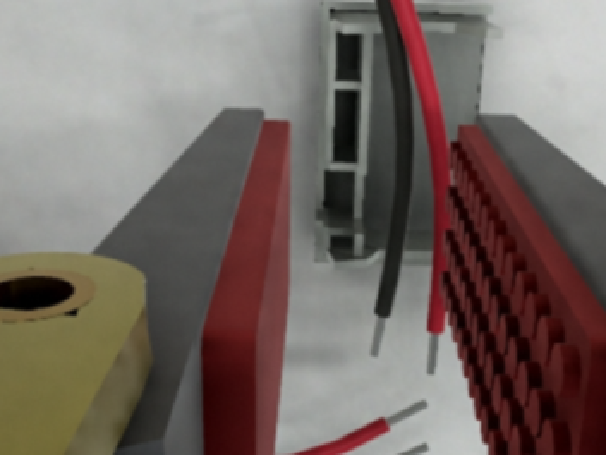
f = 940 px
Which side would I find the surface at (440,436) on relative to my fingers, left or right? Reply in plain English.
With the gripper as reference, the surface at (440,436) sits to the right.
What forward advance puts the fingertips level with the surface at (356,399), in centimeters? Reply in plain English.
Depth-wise, along the approach, the surface at (356,399) lies in front of the fingers by 5 centimeters.
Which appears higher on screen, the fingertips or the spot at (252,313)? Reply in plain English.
The fingertips are higher in the frame.
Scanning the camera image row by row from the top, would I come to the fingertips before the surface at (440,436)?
Yes.
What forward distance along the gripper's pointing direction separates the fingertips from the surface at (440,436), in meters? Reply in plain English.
The remaining forward travel before the fingers are even with the surface at (440,436) is 0.05 meters.
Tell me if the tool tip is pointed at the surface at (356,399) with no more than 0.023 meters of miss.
No
